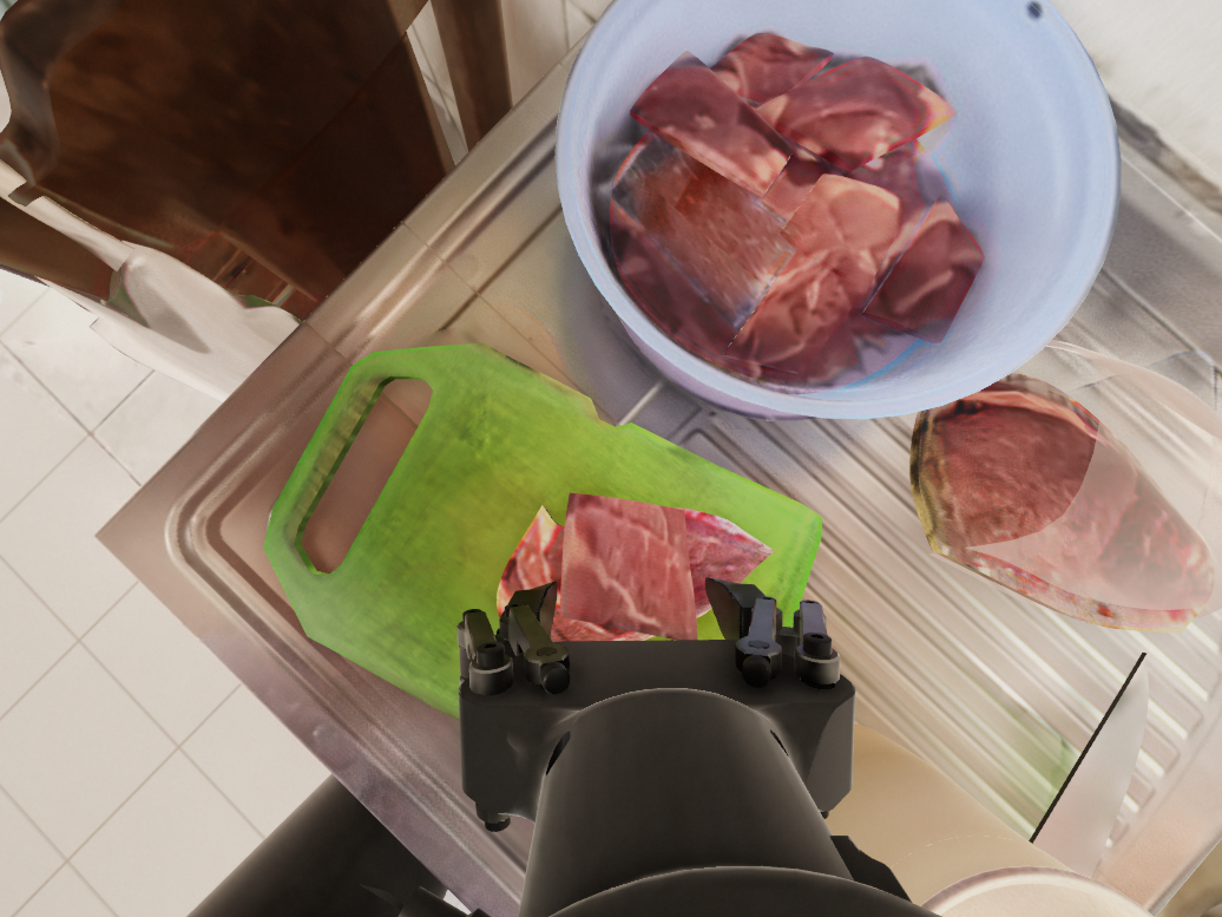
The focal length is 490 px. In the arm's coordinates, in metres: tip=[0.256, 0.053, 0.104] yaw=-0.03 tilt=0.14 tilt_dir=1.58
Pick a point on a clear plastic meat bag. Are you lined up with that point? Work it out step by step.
Clear plastic meat bag: at (1207, 545)
Where the gripper would land: (628, 575)
Gap right in the picture ≈ 0.278 m
Gap up in the picture ≈ 0.012 m
Picture right, in the arm's axes = (cos(yaw), sin(yaw)) = (cos(-0.03), sin(-0.03)) = (1.000, -0.030)
Picture up, in the arm's axes = (-sin(yaw), cos(yaw)) = (0.030, 1.000)
Move = gap right · picture right + gap up · picture up = 0.278 · (1.000, -0.030) + 0.012 · (0.030, 1.000) = (0.278, 0.004) m
Target = tip + move = (0.256, 0.053) + (0.278, 0.004) = (0.534, 0.057) m
Distance to move = √(0.278² + 0.004²) = 0.278 m
Lined up (within 0.02 m)? 0.278 ≥ 0.02, so no
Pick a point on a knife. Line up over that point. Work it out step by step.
Knife: at (1094, 787)
Where the gripper would land: (628, 575)
Gap right in the picture ≈ 0.256 m
Gap up in the picture ≈ -0.123 m
Picture right, in the arm's axes = (cos(yaw), sin(yaw)) = (cos(-0.03), sin(-0.03)) = (1.000, -0.030)
Picture up, in the arm's axes = (-sin(yaw), cos(yaw)) = (0.030, 1.000)
Move = gap right · picture right + gap up · picture up = 0.256 · (1.000, -0.030) + (-0.123) · (0.030, 1.000) = (0.252, -0.131) m
Target = tip + move = (0.256, 0.053) + (0.252, -0.131) = (0.508, -0.078) m
Distance to move = √(0.252² + (-0.131)²) = 0.284 m
Lined up before moving (within 0.02 m)? 0.284 ≥ 0.02, so no
